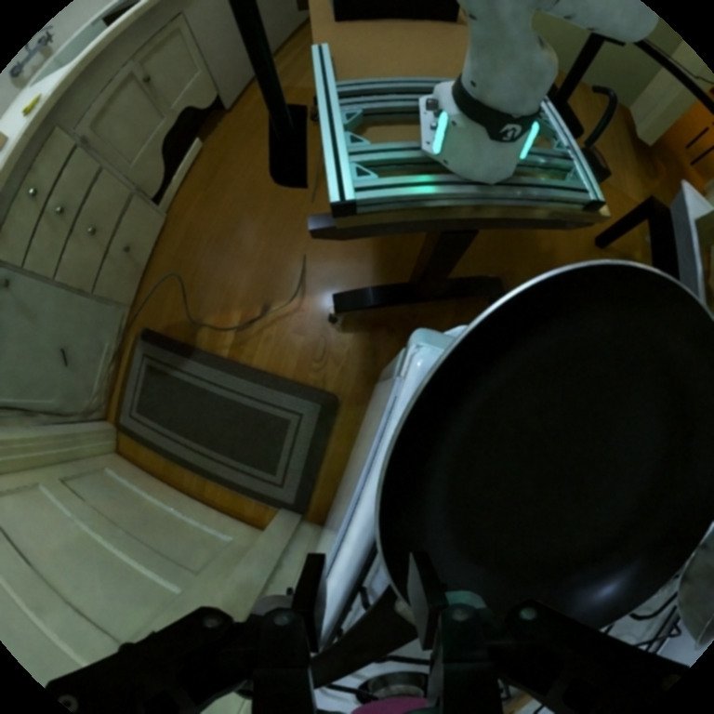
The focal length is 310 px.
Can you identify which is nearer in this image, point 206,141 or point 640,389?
point 640,389

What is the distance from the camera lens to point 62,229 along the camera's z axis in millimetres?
685

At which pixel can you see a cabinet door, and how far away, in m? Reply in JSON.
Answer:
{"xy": [131, 122], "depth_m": 0.769}

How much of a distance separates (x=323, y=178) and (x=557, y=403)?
1.394 m

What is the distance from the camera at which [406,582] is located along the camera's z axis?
6.20 inches

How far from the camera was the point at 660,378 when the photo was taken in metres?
0.145

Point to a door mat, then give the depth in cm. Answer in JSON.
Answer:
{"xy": [257, 416], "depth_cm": 113.7}

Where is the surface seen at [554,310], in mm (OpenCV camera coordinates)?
(110, -26, 150)

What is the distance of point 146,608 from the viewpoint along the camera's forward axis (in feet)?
1.504

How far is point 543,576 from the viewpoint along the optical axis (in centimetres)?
17.0

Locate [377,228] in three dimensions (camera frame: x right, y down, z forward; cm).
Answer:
(3.6, -22.0, 50.5)

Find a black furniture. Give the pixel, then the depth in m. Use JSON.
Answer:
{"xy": [666, 246], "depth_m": 0.711}

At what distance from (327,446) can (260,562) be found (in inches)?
19.98

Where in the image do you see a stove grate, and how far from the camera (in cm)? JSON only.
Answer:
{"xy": [346, 608], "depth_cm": 20.4}

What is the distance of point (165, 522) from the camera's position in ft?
2.828

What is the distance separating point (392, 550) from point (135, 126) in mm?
1533

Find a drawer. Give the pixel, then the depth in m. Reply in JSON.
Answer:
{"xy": [88, 248], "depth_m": 0.843}

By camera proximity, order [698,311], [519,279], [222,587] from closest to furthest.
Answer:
[698,311], [222,587], [519,279]

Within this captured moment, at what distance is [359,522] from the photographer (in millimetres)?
214

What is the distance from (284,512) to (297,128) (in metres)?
1.178

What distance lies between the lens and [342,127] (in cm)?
42.6

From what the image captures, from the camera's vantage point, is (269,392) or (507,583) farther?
(269,392)
